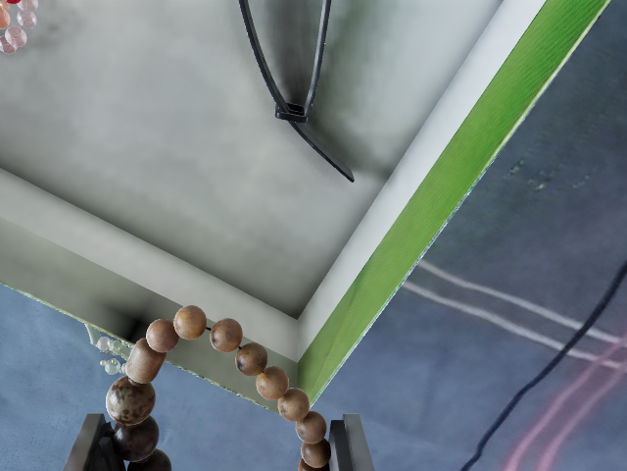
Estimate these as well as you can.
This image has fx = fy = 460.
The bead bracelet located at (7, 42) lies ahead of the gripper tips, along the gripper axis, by 5 inches.
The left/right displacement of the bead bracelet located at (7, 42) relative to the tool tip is 4 inches to the left.
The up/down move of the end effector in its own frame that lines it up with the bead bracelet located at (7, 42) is 3 inches up.
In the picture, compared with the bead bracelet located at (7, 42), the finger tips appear lower.
